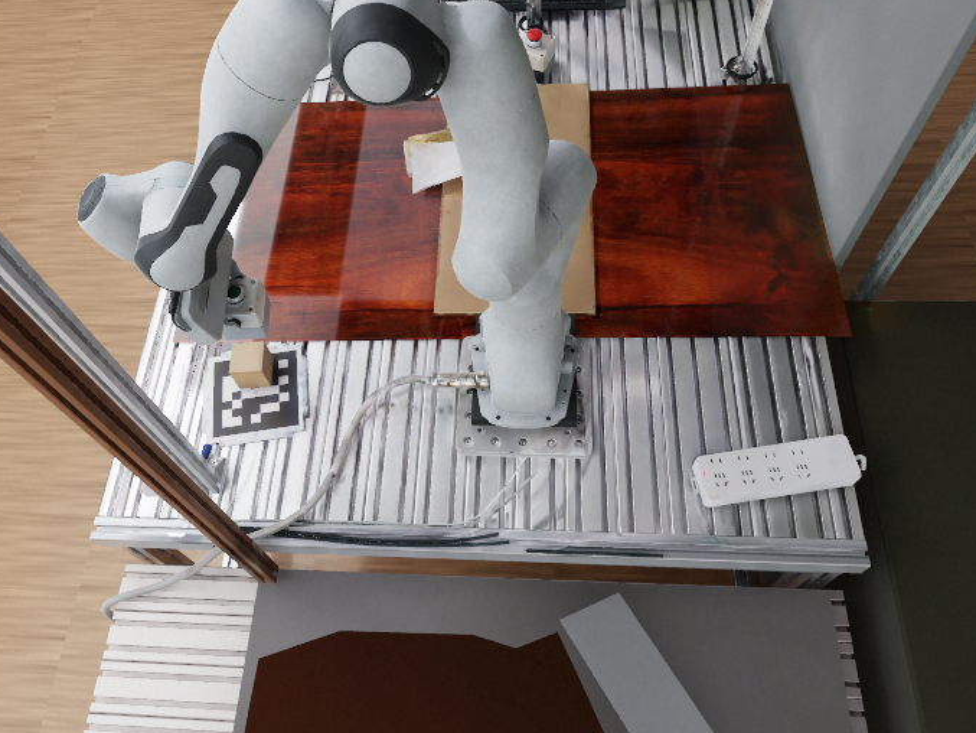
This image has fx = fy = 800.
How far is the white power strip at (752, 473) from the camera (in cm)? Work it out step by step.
True size ≈ 24.4 cm
Opposite edges: (692, 483), (854, 458)
Size in the image = sqrt((854 - 692)^2 + (483 - 458)^2) = 164 px
Distance = focal length * true size / size in the image = 800 * 24.4 / 164 = 119.0 cm
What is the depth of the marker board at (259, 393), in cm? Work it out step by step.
True size ≈ 18.6 cm
Opposite edges: (203, 402), (308, 386)
Size in the image = sqrt((308 - 203)^2 + (402 - 386)^2) = 106 px
Distance = focal length * true size / size in the image = 800 * 18.6 / 106 = 140.4 cm
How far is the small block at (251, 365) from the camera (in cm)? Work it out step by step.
True size ≈ 8.0 cm
Opposite edges: (250, 342), (253, 387)
Size in the image = sqrt((253 - 250)^2 + (387 - 342)^2) = 45 px
Distance = focal length * true size / size in the image = 800 * 8.0 / 45 = 142.2 cm
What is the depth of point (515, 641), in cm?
125.6
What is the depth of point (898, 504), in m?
1.26
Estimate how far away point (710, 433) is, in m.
1.29
